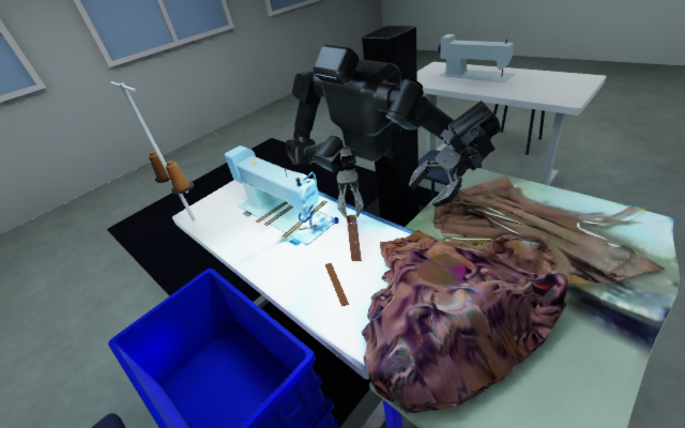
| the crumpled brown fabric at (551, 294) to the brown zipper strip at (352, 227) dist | 63.4 cm |
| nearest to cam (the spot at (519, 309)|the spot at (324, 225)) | the spot at (519, 309) |
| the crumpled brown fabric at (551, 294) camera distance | 93.3 cm |
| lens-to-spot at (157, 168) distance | 146.0 cm |
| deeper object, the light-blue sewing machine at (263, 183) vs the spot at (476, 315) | the light-blue sewing machine at (263, 183) |
